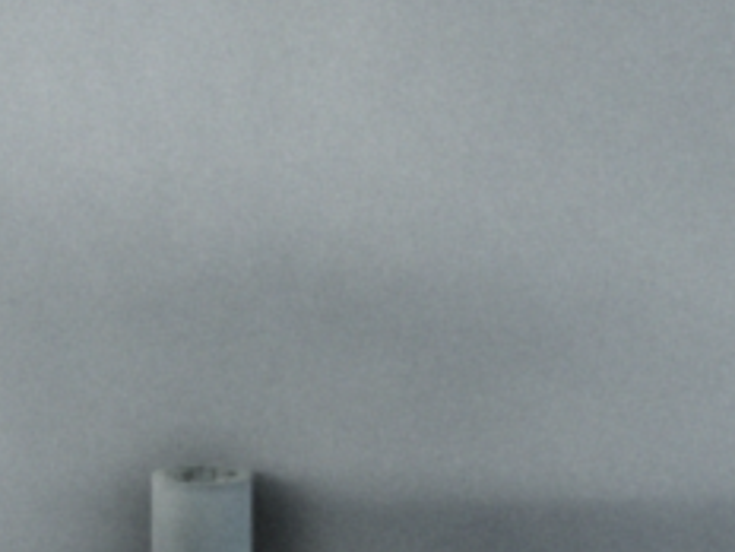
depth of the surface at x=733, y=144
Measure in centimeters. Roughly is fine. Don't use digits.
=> Nineteen centimetres.
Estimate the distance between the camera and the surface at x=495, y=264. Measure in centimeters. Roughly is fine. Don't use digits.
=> Eighteen centimetres.
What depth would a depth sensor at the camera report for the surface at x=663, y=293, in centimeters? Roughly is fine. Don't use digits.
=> Nineteen centimetres.
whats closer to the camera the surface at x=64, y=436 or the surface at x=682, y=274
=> The surface at x=64, y=436.
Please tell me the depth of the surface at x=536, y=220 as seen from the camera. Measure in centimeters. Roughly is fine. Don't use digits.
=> Nineteen centimetres.
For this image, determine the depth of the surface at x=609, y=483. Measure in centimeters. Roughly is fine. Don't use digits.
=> Nineteen centimetres.
